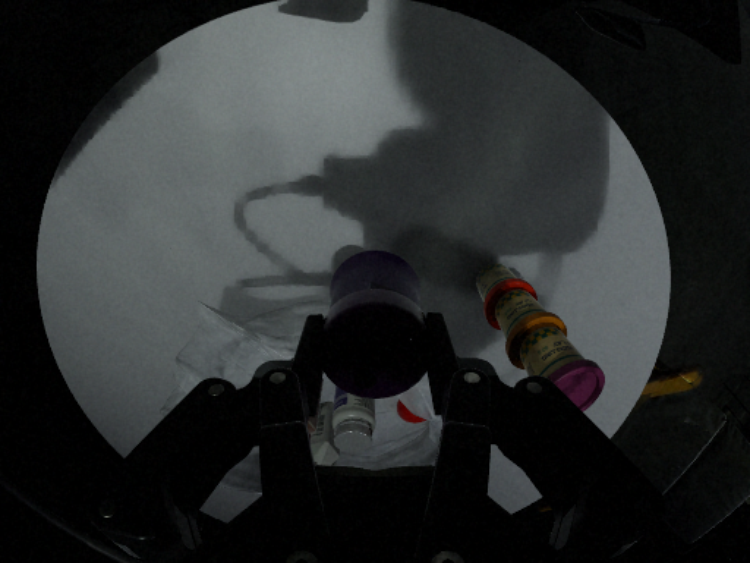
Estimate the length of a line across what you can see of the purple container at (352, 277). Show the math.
Real span: about 4.1 cm
Edge pixels: (332, 278), (417, 278)
Span in pixels = 417 - 332 = 85 px
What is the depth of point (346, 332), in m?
0.118
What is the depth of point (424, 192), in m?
0.295
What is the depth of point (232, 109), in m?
0.256
